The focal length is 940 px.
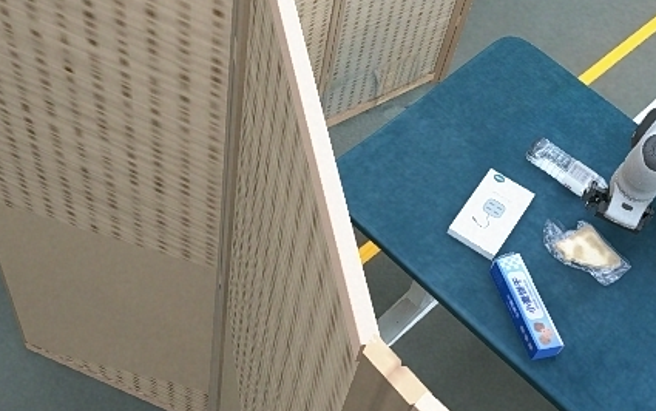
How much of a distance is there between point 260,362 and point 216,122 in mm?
341

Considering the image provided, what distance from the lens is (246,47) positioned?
3.689 ft

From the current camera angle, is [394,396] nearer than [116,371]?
Yes

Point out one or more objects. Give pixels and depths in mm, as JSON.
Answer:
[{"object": "clear water bottle", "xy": [570, 172], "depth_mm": 2035}, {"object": "bread slice", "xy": [576, 254], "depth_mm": 1963}, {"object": "blue cracker box", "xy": [516, 288], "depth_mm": 1867}, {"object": "white box", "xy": [488, 218], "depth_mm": 1982}]

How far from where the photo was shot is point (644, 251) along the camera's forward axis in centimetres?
201.4

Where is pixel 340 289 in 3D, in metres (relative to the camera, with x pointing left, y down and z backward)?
(-0.010, 0.066, -0.744)

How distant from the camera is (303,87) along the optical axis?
0.821 m

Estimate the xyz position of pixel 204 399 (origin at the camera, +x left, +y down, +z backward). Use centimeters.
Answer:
(29.1, 45.8, -227.2)

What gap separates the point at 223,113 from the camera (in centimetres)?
131.9

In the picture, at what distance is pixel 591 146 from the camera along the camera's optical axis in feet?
7.071

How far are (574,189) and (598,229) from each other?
10.1 cm

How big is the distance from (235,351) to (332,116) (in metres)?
1.436

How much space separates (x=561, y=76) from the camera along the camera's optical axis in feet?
7.422

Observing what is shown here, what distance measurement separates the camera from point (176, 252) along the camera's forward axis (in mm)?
1716

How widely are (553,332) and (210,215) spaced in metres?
0.724

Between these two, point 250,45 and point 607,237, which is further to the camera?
point 607,237

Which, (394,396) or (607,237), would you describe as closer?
(394,396)

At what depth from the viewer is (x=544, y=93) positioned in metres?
2.225
